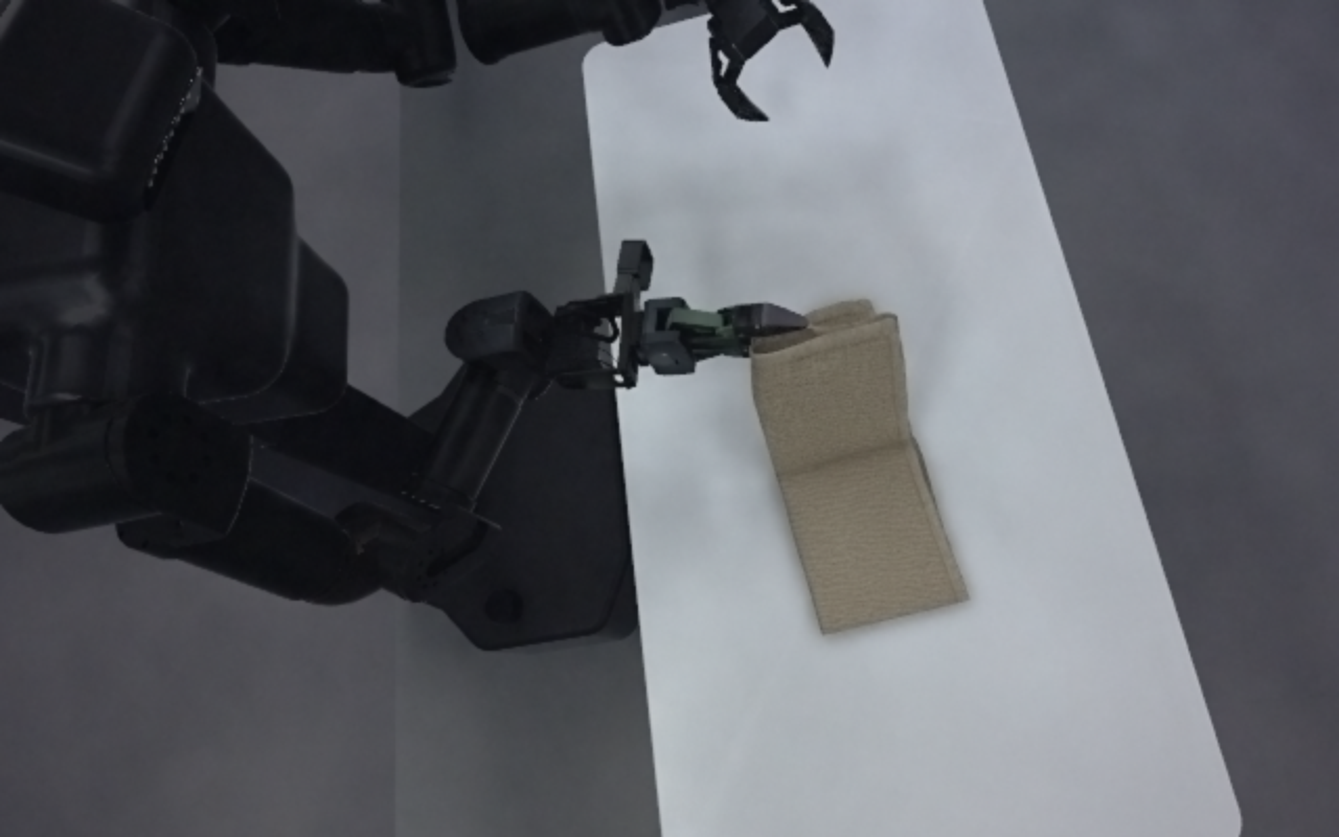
Prompt: How far from the camera would you say the folded brown towel is?
1: 36.2 inches
2: 65.0 inches
3: 11.2 inches
4: 20.1 inches
Response: 1

Prompt: If you measured the folded brown towel with a tape, what would you get along its longest side?
1: 15.3 inches
2: 7.3 inches
3: 3.5 inches
Response: 1

Prompt: What is the width of the folded brown towel?
1: 23.2 inches
2: 43.2 inches
3: 12.5 inches
4: 6.7 inches
Response: 4

